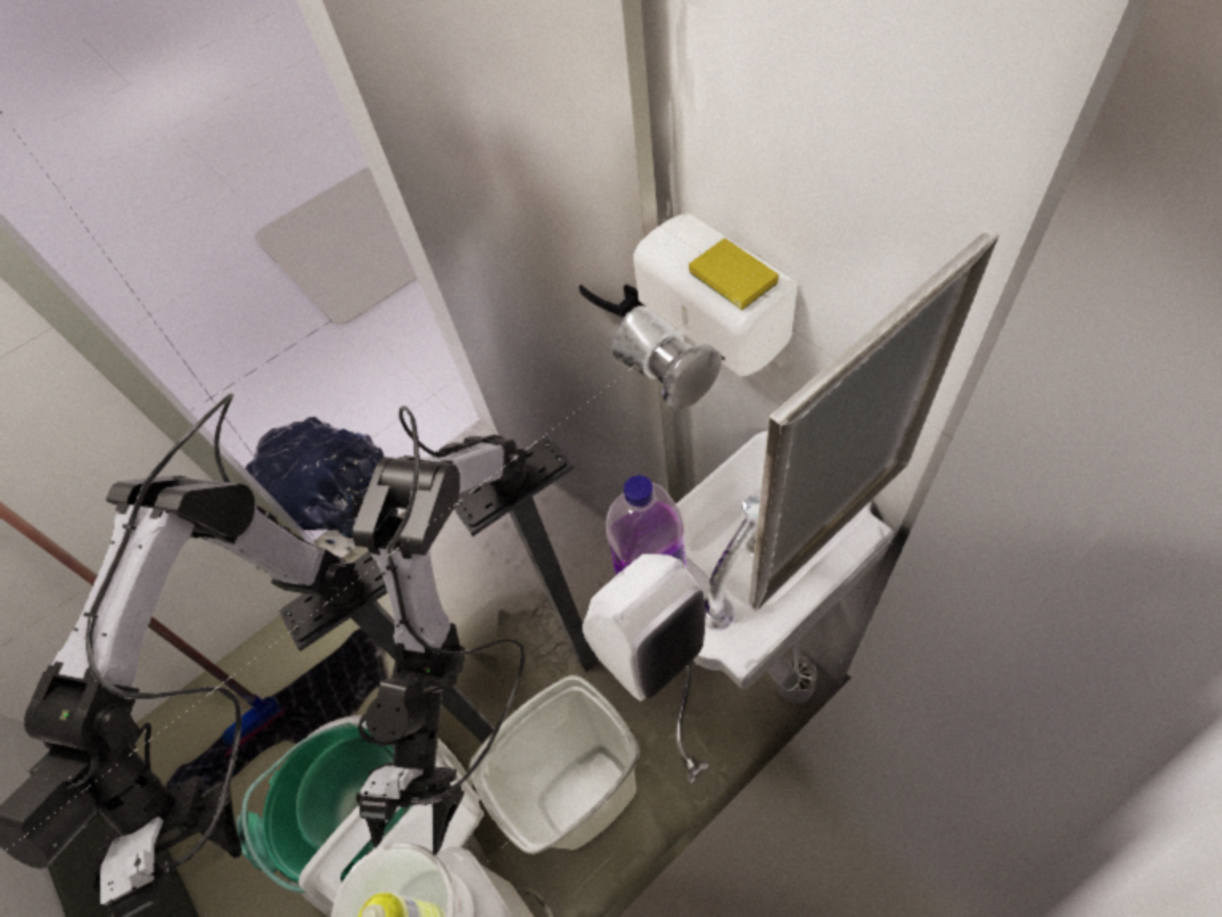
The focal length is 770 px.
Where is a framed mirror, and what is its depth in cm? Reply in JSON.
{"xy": [895, 392], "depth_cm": 82.6}
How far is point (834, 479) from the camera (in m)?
0.875
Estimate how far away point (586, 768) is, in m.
1.989
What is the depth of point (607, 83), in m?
1.060
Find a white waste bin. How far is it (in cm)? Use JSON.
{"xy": [573, 717], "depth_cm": 180.0}
